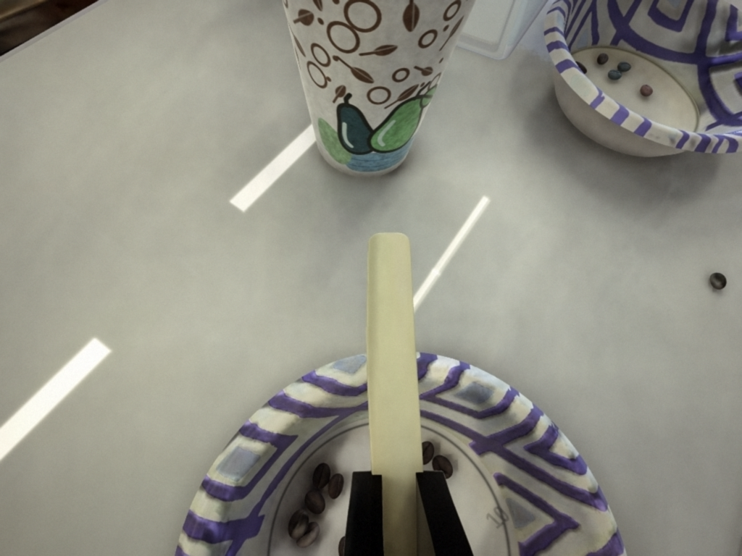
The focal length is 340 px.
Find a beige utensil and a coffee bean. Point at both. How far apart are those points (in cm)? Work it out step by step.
Beige utensil: at (385, 256), depth ≈ 9.2 cm
Coffee bean: at (297, 525), depth ≈ 13.3 cm
Difference across the image ≈ 10.7 cm
Depth difference = 13.3 − 9.2 = 4.1 cm
Straight-line distance = √(difference across the image² + depth difference²) = √(10.7² + 4.1²) = 11.5 cm
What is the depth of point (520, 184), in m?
0.211
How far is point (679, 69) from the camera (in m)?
0.246
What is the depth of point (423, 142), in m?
0.216
